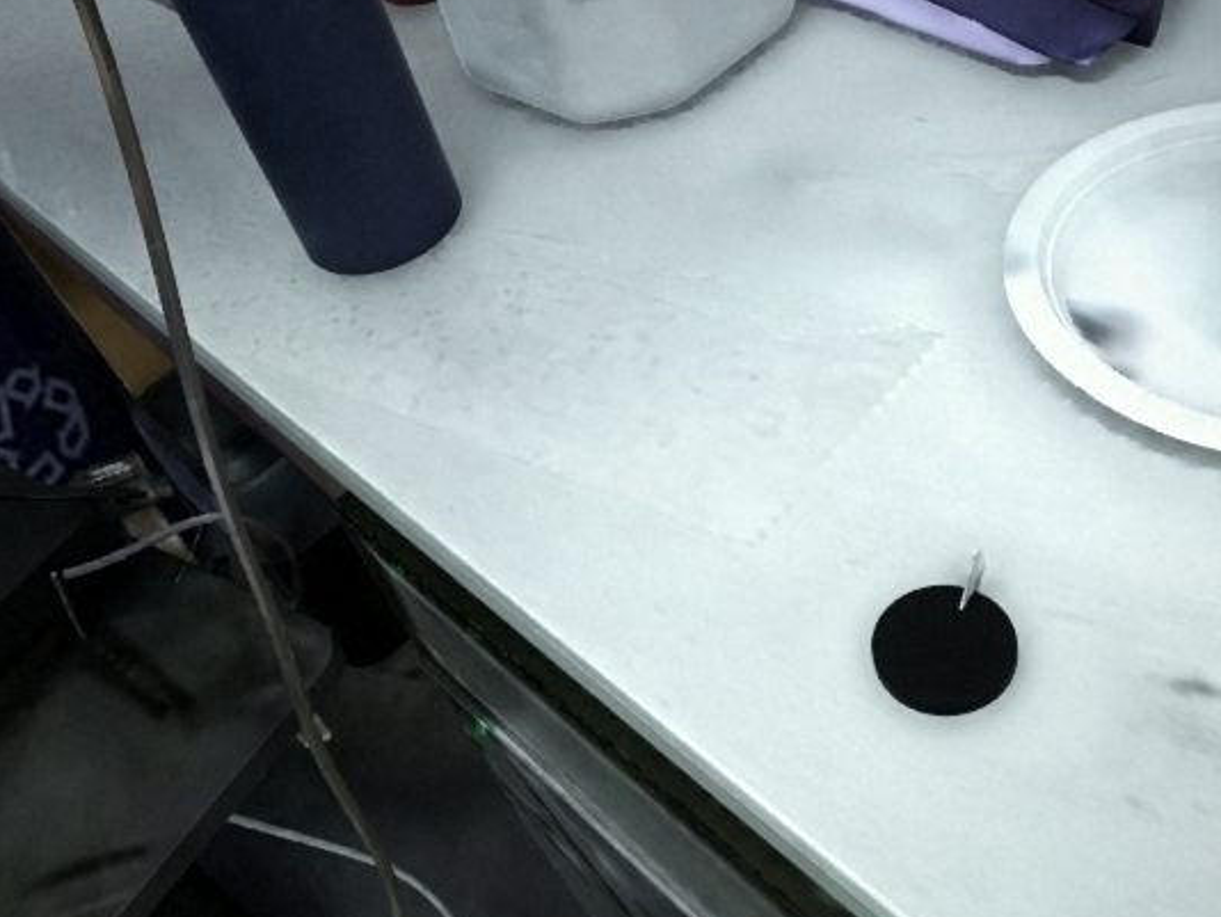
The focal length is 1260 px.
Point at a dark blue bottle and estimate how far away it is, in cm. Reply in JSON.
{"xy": [318, 46], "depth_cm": 46.4}
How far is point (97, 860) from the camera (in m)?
0.521
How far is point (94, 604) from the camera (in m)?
0.623
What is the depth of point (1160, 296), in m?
0.429
